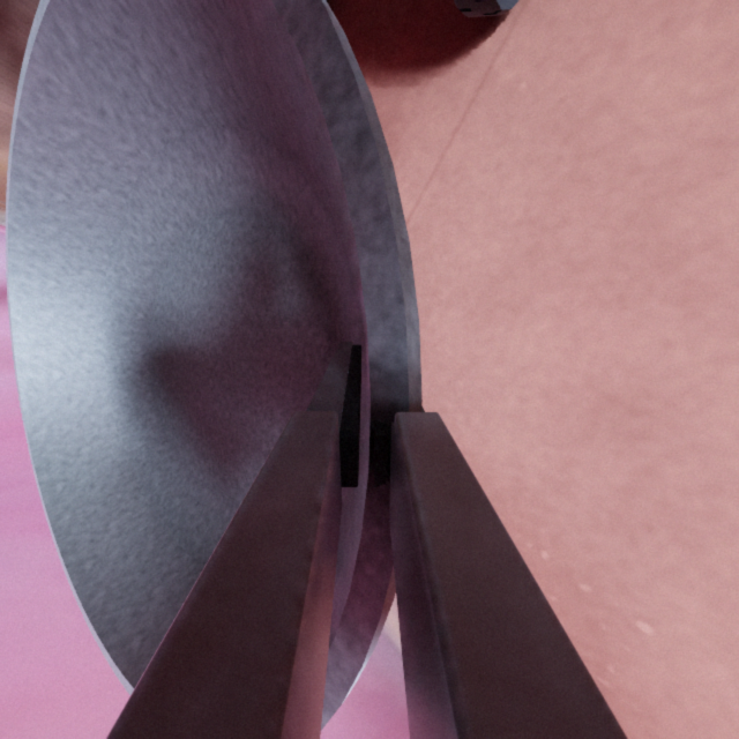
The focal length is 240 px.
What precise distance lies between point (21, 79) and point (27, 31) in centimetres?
116.0

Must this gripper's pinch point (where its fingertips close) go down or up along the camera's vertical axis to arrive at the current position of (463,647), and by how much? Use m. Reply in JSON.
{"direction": "down", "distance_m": 0.019}

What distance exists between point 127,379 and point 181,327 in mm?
84

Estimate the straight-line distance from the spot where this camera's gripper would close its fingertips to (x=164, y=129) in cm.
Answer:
17.4

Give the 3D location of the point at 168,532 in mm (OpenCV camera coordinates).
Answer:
(-146, 118, 171)

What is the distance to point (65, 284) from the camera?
0.180 metres

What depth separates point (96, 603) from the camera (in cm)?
14.2

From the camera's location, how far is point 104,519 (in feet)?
0.567

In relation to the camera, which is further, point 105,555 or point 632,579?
point 632,579

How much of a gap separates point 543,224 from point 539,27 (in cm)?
21.0

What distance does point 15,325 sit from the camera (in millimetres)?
174

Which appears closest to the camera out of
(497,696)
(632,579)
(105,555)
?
(497,696)

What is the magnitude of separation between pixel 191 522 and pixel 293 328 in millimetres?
164

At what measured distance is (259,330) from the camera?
0.457 ft

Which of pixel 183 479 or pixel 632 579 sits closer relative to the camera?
pixel 183 479

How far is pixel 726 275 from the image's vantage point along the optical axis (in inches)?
7.66

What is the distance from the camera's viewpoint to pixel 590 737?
0.011 meters

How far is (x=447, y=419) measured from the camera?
0.984 ft

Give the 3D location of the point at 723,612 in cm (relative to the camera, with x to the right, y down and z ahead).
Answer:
(29.4, 20.2, 19.7)

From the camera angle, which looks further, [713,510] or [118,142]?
[713,510]

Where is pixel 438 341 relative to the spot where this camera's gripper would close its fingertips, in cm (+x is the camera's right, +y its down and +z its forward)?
(9.0, -3.4, 22.4)

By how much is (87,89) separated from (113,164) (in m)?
0.035

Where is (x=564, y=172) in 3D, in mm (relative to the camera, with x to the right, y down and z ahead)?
(200, -202, 243)

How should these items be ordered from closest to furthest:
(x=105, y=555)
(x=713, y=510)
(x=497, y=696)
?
(x=497, y=696) → (x=105, y=555) → (x=713, y=510)

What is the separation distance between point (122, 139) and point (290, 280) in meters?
0.131

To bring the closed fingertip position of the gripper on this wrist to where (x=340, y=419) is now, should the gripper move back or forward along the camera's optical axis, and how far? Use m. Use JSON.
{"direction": "back", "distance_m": 0.041}

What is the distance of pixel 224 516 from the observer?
0.533ft
